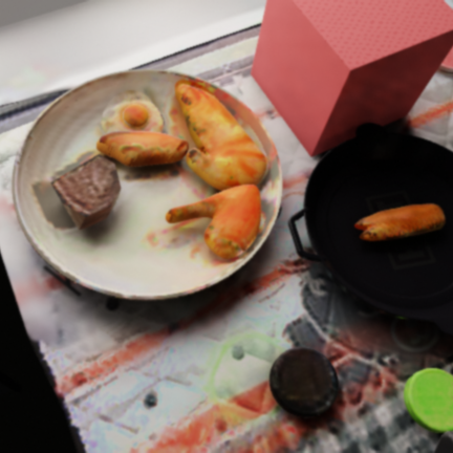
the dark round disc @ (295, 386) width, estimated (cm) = 4.5
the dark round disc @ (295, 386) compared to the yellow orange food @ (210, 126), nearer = dark round disc
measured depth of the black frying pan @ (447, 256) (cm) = 38.2
